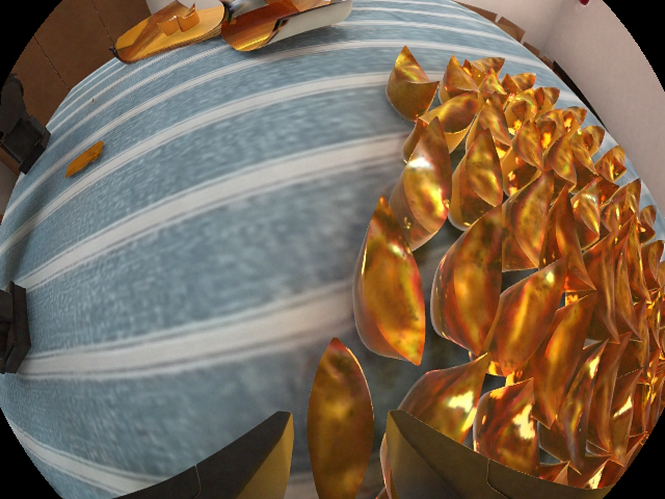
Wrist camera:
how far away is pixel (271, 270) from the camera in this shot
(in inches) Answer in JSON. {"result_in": 4}
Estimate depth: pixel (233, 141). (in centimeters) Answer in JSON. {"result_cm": 14}
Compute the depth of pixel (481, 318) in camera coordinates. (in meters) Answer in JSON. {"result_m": 0.07}
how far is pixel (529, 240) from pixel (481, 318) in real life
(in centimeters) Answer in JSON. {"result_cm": 4}
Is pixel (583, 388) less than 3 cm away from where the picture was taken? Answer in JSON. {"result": false}
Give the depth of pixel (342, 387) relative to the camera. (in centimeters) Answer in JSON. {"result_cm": 7}
